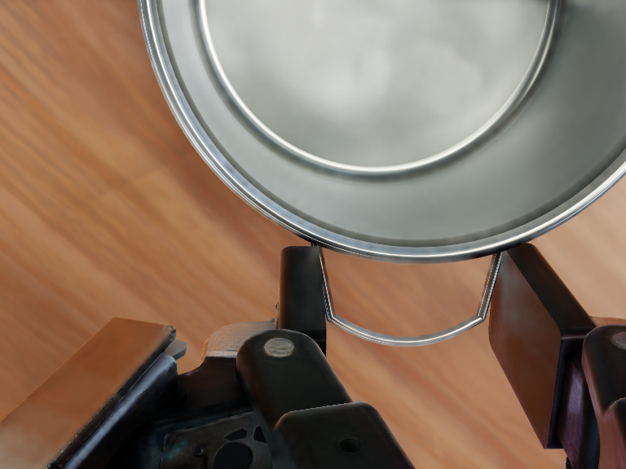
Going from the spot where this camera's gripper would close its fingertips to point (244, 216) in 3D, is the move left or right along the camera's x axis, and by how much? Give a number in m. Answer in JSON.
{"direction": "left", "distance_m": 0.035}

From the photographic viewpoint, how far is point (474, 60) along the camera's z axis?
0.692ft

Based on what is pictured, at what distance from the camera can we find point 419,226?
0.549 ft

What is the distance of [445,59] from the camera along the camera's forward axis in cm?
21.1

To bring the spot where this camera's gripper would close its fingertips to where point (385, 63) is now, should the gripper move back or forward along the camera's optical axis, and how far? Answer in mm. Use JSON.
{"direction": "forward", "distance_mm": 39}

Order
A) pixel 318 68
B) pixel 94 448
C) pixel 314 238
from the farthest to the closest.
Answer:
1. pixel 318 68
2. pixel 314 238
3. pixel 94 448

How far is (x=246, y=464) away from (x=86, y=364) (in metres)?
0.028

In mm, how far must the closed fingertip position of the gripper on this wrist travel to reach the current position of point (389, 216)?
15

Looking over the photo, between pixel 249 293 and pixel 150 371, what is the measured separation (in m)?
0.111

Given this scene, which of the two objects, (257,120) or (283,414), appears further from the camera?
(257,120)

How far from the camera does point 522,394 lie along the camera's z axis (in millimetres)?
153

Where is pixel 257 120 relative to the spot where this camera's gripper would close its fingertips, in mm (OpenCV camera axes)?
(-31, -38, 40)

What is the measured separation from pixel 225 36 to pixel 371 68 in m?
0.036

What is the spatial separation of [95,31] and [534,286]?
122 millimetres

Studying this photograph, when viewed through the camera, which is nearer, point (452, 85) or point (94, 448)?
point (94, 448)

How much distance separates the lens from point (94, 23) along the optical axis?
207mm

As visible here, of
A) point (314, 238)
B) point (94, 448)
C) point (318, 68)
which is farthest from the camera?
point (318, 68)

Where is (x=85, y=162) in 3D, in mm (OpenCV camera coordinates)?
(-56, -18, 214)

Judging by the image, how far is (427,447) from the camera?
0.782 ft

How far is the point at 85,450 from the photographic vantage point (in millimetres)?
98

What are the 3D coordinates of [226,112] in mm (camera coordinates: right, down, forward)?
(-20, -28, 197)

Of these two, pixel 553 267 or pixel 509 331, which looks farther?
pixel 553 267

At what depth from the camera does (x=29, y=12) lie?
8.07 inches

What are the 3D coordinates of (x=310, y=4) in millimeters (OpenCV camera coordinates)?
(-1, -54, 206)

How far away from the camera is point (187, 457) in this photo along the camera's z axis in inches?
4.56

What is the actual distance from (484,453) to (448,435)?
0.038 ft
